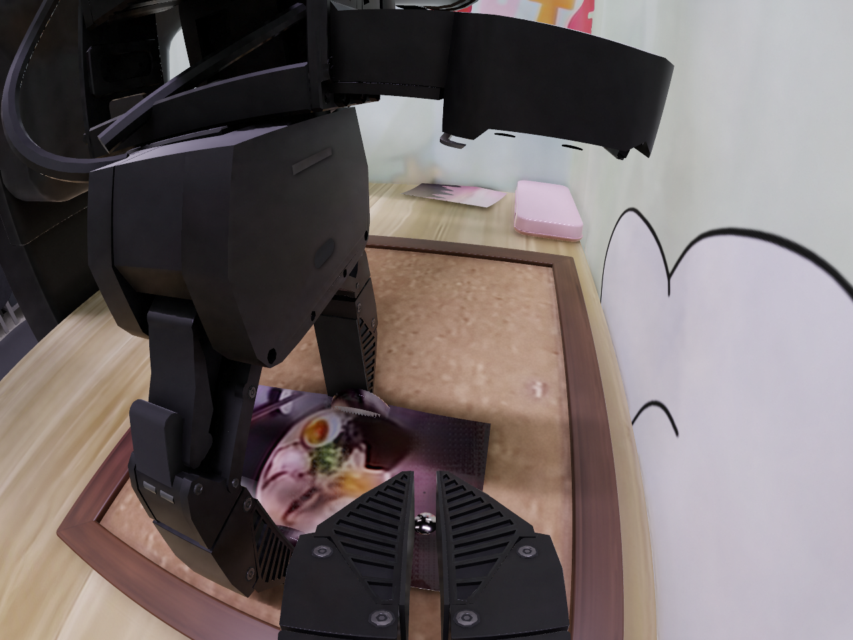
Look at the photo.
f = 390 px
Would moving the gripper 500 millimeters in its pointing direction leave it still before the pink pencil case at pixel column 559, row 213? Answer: No.
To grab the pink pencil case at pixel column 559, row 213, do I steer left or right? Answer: Right, as far as I can tell.
